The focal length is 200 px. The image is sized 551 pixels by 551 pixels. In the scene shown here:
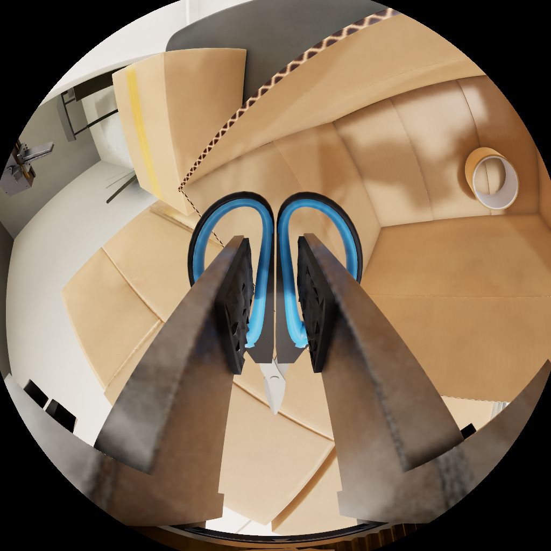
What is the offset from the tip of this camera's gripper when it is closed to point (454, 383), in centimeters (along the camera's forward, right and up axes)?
(3.2, 16.5, -10.4)

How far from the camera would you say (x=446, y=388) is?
0.380ft

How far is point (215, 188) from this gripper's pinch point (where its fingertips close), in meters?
0.100

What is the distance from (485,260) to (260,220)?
299 millimetres

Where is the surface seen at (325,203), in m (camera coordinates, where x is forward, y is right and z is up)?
(0.063, 0.017, 0.024)

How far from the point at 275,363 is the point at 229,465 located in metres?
0.259

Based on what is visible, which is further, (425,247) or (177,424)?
(425,247)

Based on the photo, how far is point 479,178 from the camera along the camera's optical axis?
0.176 meters

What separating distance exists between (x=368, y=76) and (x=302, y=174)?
148mm

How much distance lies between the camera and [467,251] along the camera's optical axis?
19.6cm

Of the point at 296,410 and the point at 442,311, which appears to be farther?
the point at 296,410

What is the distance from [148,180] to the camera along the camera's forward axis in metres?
0.411

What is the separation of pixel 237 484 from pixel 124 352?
0.974 feet

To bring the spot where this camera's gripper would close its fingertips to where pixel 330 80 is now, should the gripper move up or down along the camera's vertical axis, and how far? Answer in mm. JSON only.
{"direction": "up", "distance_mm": 87}

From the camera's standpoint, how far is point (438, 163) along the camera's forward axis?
215 millimetres

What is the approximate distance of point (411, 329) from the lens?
0.187m

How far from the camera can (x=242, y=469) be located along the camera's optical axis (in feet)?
0.636

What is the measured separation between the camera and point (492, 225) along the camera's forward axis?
0.183 meters

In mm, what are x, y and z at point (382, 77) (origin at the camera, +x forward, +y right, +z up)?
(75, 74, 137)

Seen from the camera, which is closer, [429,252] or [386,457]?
[386,457]

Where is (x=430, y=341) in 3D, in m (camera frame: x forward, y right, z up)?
(0.161, 0.165, -0.070)

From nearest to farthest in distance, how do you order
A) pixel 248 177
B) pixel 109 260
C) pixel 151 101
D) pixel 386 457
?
pixel 386 457 → pixel 248 177 → pixel 151 101 → pixel 109 260

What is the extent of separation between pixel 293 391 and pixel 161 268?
35.3 cm

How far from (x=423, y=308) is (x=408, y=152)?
0.249 m

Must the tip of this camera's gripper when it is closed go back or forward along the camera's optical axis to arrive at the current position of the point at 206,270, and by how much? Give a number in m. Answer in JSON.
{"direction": "back", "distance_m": 0.033}

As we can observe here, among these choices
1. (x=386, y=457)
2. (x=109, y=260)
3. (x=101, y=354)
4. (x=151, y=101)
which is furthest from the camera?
(x=109, y=260)

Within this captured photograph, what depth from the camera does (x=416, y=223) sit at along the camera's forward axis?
1.034 ft
